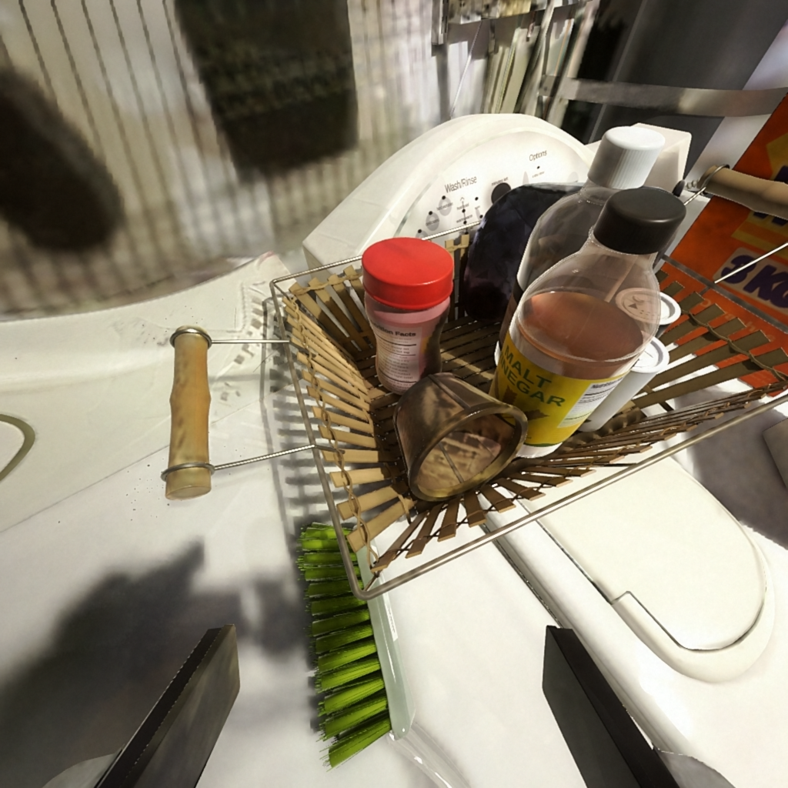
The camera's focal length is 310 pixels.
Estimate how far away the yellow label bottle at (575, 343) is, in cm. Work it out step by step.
Physical span: about 7.0 cm
Opposite edges: (523, 295), (618, 383)
Apparent span = sqrt((618 - 523)^2 + (383 - 295)^2) = 129 px
Distance from the camera = focal length * physical span / apparent span = 310 * 7.0 / 129 = 16.8 cm
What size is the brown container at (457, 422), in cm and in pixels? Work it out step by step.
Physical span: about 8.7 cm
Opposite edges: (419, 498), (478, 389)
Apparent span = sqrt((478 - 419)^2 + (498 - 389)^2) = 124 px
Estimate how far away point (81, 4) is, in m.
0.32
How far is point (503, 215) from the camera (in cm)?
31.0
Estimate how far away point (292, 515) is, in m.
0.27
